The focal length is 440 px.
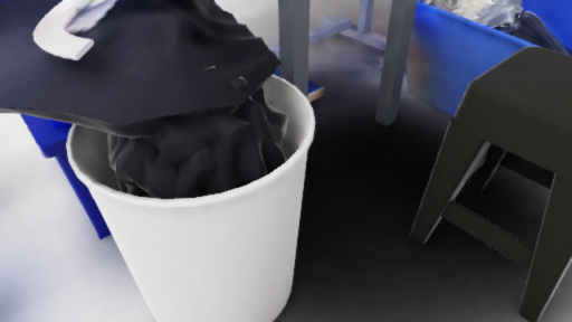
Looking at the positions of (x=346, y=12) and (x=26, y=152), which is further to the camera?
(x=346, y=12)

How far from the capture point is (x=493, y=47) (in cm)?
129.2

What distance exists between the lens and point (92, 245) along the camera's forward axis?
1.128 meters

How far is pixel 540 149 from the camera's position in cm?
78.8

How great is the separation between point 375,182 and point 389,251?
10.02 inches

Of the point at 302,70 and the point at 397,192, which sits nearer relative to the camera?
the point at 302,70

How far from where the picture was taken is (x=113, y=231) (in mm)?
743

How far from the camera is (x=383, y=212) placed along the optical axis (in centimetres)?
120.8

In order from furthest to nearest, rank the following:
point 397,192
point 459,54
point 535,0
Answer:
point 535,0 > point 459,54 > point 397,192

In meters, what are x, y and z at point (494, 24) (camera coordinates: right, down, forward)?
(0.672, -0.441, 1.425)

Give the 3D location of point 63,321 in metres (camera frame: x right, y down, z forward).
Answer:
(-0.486, 0.349, 0.964)

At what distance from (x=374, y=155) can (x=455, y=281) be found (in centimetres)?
48.5

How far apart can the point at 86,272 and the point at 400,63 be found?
1067 millimetres

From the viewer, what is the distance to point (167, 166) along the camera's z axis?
2.181 ft

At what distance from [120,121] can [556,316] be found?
3.198 feet

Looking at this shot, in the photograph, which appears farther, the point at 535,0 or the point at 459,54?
the point at 535,0

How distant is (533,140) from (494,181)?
549 millimetres

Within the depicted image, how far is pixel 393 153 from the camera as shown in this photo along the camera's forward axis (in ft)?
4.625

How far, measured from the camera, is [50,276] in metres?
1.055

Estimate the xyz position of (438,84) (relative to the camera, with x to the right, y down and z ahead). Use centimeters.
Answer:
(53.4, -26.8, 154.7)

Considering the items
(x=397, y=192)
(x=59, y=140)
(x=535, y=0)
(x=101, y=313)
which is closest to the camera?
(x=59, y=140)

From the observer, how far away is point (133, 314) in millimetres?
975

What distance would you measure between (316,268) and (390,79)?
68.2 cm
